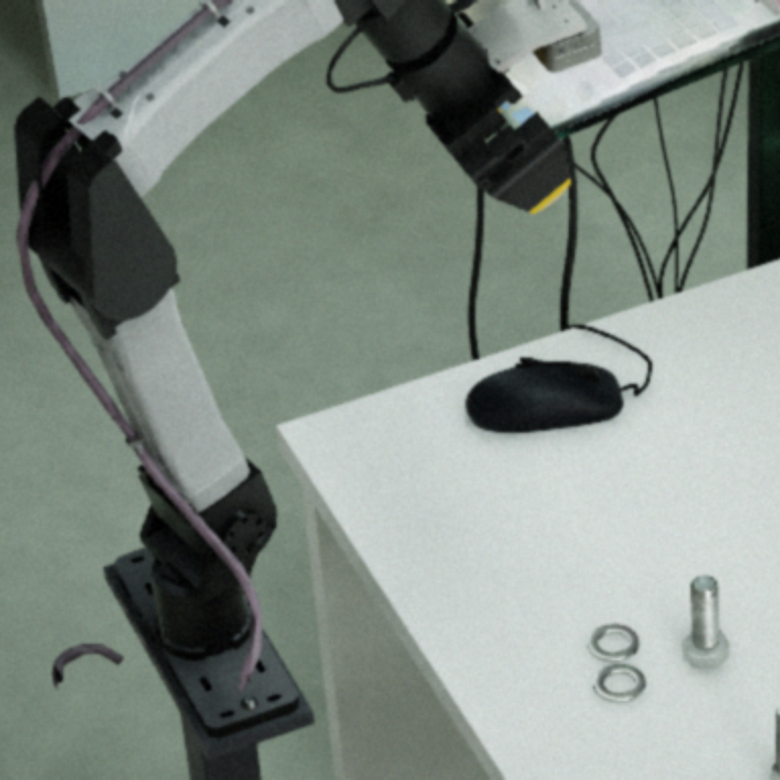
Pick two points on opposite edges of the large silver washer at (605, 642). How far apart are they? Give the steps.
Physical span: about 3.7 cm
Endpoints: (587, 642), (639, 642)
Span in pixels = 639 - 587 = 52 px
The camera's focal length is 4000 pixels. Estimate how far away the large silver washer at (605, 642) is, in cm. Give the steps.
Distance = focal length * physical span / span in pixels = 4000 * 3.7 / 52 = 284.6 cm
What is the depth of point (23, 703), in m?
3.897
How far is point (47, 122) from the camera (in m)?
2.539
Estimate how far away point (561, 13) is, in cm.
269.6
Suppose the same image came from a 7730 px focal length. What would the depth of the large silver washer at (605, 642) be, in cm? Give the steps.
Distance = focal length * physical span / span in pixels = 7730 * 3.7 / 52 = 550.0 cm
